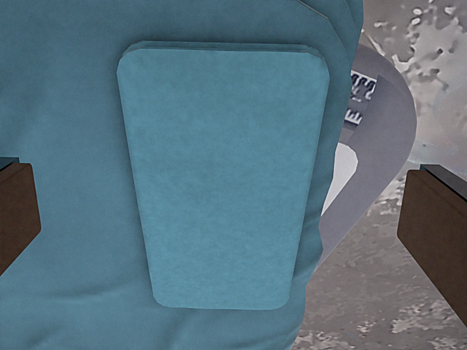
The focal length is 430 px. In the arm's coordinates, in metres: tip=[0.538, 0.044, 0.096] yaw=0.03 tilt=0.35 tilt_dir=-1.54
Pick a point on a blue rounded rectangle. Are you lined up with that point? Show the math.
Blue rounded rectangle: at (194, 171)
Spot straight below the gripper: (224, 97)
Offset right in the image ≈ -0.009 m
Offset up in the image ≈ -0.027 m
Image right, in the arm's axes = (cos(yaw), sin(yaw)) = (cos(0.03), sin(0.03)) = (1.000, 0.030)
Image up, in the arm's axes = (-sin(yaw), cos(yaw)) = (-0.030, 1.000)
Move = offset right · image right + offset up · image up = -0.009 · (1.000, 0.030) + (-0.027) · (-0.030, 1.000) = (-0.008, -0.027) m
Target = tip + move = (0.538, 0.044) + (-0.008, -0.027) = (0.530, 0.017) m
Distance to move = √((-0.008)² + (-0.027)²) = 0.028 m
Lined up (within 0.02 m)? 0.028 ≥ 0.02, so no
